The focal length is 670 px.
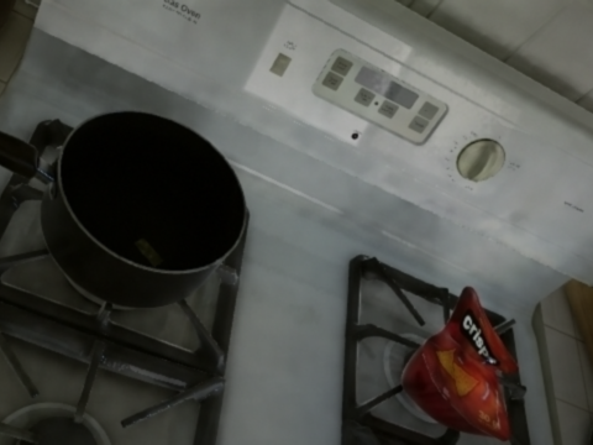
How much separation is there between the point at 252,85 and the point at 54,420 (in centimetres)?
37.2

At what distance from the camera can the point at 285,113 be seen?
70.7cm

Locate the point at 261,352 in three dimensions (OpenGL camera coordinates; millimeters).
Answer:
(-37, -138, -705)

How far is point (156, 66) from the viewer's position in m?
0.663

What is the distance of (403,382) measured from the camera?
0.735m

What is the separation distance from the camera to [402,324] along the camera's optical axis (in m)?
0.879

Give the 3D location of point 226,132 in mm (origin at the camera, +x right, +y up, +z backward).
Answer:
(-83, 106, -787)

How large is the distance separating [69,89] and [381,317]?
18.64 inches

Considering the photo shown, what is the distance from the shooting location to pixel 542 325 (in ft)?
3.139

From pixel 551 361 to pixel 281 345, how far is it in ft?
1.355

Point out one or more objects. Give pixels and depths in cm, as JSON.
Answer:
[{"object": "black pot", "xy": [106, 207], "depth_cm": 67.0}, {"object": "stove grate", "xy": [52, 335], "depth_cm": 58.9}, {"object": "red chip packet", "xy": [462, 346], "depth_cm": 72.8}]

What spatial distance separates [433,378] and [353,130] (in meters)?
0.273

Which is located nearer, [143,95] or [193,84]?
[193,84]

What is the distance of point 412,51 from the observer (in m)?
0.679

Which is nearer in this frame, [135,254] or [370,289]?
[135,254]

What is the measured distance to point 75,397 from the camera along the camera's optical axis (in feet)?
1.994

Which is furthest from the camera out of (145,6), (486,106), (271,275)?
(271,275)

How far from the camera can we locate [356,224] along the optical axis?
87.9cm
